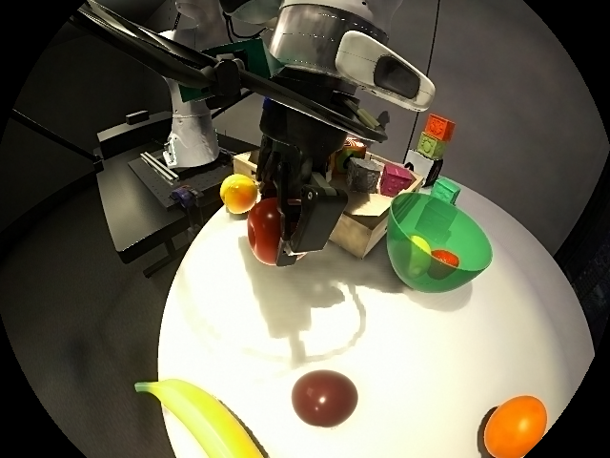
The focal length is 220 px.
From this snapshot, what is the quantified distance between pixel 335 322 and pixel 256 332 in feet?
0.270

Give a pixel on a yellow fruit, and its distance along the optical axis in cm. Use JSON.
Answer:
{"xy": [238, 202], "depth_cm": 30.5}

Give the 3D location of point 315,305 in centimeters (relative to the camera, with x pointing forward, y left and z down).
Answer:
(22.8, -1.2, 8.4)

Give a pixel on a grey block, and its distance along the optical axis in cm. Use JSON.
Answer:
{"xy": [359, 168], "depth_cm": 39.6}

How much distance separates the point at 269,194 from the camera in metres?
0.247

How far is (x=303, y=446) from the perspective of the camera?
0.114m

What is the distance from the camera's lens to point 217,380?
151mm

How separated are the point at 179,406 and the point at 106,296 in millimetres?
1802

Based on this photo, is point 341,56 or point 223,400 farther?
point 223,400

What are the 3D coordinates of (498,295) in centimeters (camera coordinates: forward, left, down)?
(24.6, -31.9, 10.9)

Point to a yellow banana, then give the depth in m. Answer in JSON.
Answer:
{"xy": [215, 423], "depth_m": 0.099}

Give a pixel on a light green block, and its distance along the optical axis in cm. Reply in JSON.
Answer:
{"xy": [432, 143], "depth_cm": 44.7}

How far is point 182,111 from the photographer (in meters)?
0.440

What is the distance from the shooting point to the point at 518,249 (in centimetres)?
35.0

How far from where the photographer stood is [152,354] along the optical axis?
93.3 centimetres

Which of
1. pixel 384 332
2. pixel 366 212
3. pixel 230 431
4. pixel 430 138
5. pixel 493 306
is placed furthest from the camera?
pixel 430 138

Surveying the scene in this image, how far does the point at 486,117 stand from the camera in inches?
23.95

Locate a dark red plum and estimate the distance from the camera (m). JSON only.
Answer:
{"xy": [310, 400], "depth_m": 0.115}

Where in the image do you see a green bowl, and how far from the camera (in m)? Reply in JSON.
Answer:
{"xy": [416, 272], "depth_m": 0.209}

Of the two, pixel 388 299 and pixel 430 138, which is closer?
pixel 388 299

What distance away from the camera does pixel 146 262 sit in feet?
4.743

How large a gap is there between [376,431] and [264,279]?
0.669ft

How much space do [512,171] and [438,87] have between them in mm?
492
